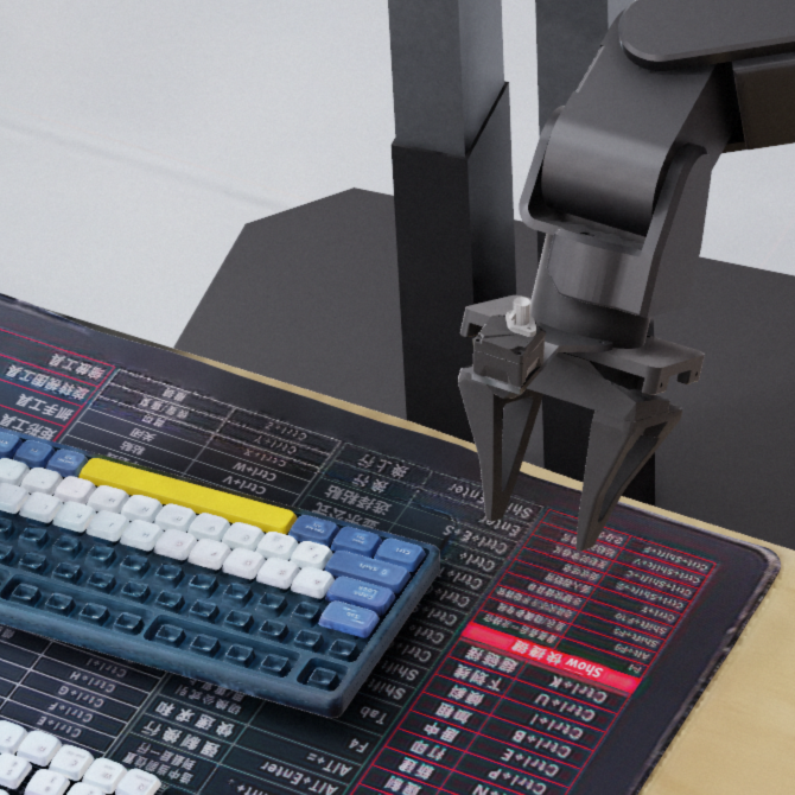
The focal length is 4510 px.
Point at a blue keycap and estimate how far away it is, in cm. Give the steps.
Position in the image: (343, 590)
Edge pixels: (329, 586), (390, 603)
Apparent size = √((390 − 329)² + (603 − 586)²) = 63 px
Actual size ≈ 3.2 cm
Distance = focal length × actual size / apparent size = 4510 × 3.2 / 63 = 229.1 cm
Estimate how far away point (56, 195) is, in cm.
367.4
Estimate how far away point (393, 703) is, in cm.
221.5
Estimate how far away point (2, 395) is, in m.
2.39
